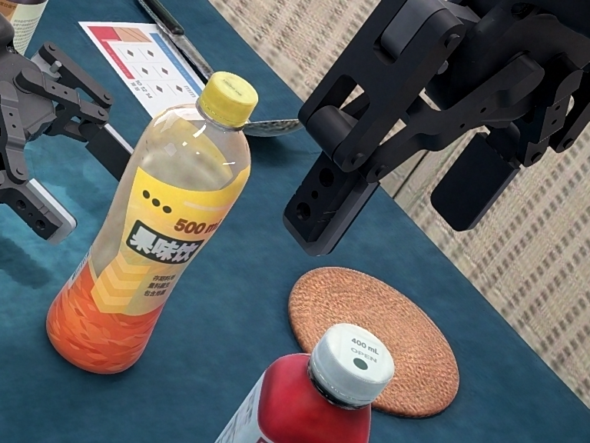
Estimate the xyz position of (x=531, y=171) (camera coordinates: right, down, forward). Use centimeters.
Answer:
(25.1, -5.3, 121.0)

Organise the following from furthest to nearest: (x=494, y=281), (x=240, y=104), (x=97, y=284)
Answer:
1. (x=494, y=281)
2. (x=97, y=284)
3. (x=240, y=104)

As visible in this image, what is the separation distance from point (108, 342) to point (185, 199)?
12.4cm

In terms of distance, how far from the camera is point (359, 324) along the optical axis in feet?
3.00

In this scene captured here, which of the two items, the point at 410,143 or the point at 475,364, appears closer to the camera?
the point at 410,143

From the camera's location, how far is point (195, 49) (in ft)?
3.66

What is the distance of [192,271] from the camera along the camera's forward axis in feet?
2.86

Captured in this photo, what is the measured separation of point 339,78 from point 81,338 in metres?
0.41

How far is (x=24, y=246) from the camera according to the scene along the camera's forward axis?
0.80 meters

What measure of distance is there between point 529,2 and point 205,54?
819mm

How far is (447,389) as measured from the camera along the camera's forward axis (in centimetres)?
90.7

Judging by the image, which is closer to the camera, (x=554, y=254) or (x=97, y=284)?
(x=97, y=284)

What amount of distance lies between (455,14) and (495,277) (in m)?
0.90

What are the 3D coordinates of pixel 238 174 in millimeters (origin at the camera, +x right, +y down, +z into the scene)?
(-33, -27, 661)

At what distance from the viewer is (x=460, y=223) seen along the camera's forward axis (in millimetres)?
467

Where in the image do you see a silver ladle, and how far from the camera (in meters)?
(195,58), 1.103 meters

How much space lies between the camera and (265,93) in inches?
45.18

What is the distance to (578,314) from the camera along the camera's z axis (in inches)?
44.09

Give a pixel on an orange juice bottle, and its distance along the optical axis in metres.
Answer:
[94, 311], 0.711 metres
